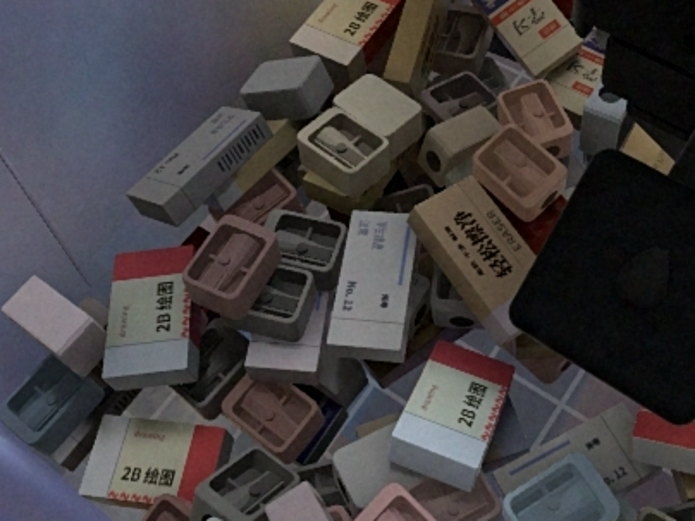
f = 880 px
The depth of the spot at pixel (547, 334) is 17.4 cm.
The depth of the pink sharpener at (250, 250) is 28.2 cm.
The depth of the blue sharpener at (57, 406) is 30.6 cm.
